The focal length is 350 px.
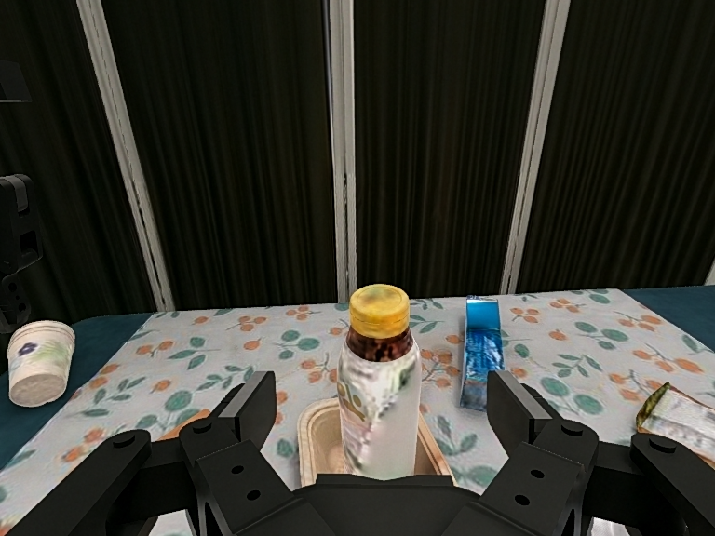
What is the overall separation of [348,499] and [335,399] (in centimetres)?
32.4

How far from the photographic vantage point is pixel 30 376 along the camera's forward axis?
415 millimetres

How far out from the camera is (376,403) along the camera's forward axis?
225mm

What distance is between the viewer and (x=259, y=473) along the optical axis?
0.07 m

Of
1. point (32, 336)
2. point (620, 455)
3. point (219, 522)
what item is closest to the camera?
point (219, 522)

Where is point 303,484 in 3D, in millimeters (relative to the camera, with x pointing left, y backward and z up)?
(46, -296, -185)

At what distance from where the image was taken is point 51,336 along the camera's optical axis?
1.547 feet

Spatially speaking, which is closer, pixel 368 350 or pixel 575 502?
pixel 575 502

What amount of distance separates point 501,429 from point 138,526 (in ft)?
0.37

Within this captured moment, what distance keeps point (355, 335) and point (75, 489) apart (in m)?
0.16

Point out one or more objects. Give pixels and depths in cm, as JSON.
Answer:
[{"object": "blue box", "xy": [485, 333], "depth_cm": 47.4}, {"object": "white cup", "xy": [45, 382], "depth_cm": 43.3}]

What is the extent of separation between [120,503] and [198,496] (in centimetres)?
2.7

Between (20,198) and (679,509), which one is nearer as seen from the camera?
(679,509)

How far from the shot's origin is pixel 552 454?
76mm

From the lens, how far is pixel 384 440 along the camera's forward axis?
0.795 feet

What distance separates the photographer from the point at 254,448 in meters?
0.08

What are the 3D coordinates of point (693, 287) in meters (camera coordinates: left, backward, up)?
(-0.659, -0.681, -0.037)

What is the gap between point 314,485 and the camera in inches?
3.03
